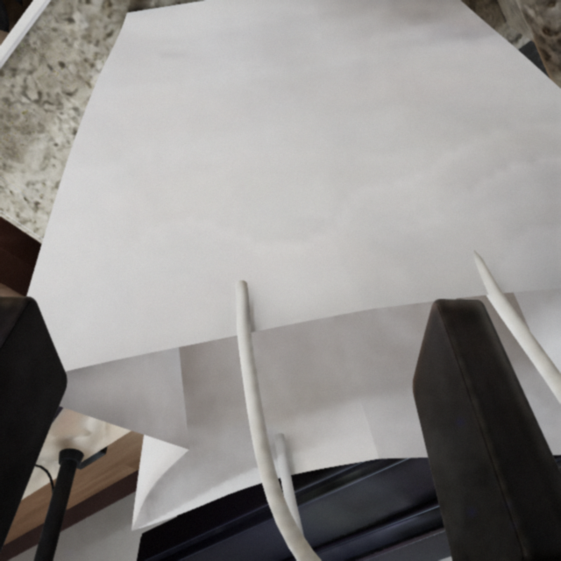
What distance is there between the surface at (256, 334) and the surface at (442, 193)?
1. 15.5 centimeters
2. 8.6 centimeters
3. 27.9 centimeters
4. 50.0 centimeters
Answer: 1
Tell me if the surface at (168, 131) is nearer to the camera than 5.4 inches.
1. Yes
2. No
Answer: 2
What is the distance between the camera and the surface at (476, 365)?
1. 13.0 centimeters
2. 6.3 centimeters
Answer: 2
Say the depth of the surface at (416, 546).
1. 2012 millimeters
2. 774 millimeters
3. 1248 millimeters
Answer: 3
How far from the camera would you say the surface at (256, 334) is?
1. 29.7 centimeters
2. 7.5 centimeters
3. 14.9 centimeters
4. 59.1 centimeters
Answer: 1
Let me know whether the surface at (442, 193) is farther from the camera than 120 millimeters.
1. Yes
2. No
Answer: 1
